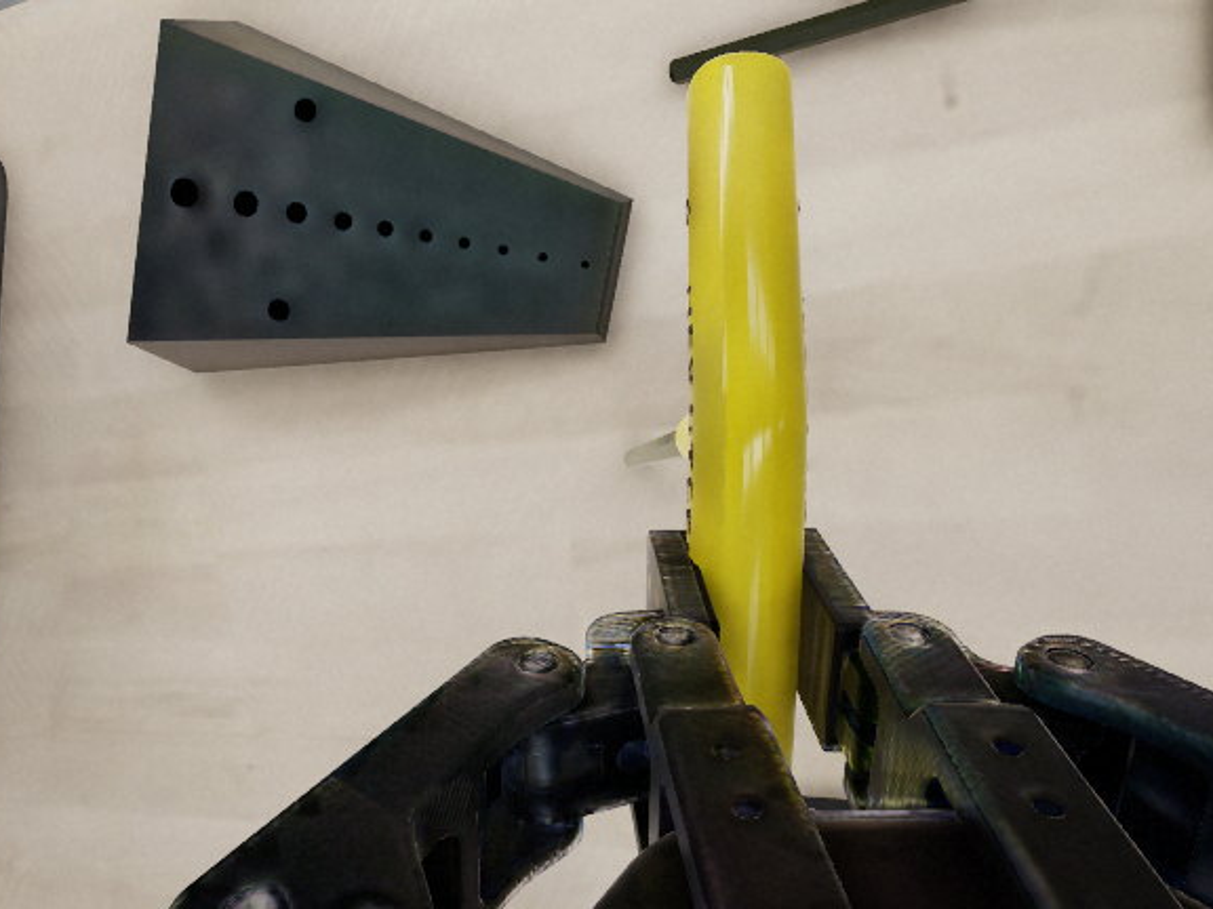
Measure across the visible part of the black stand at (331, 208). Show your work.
Actual size ≈ 19.5 cm
Edges: (143, 189), (625, 239)
Apparent size = sqrt((625 - 143)^2 + (239 - 189)^2) = 485 px
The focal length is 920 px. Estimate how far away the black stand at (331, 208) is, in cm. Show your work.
Depth = focal length * actual size / apparent size = 920 * 19.5 / 485 = 37.0 cm
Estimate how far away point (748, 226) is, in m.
0.146
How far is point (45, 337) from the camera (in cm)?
46.1
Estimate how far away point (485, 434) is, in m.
0.379
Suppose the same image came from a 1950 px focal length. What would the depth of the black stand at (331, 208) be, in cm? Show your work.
Depth = focal length * actual size / apparent size = 1950 * 19.5 / 485 = 78.4 cm
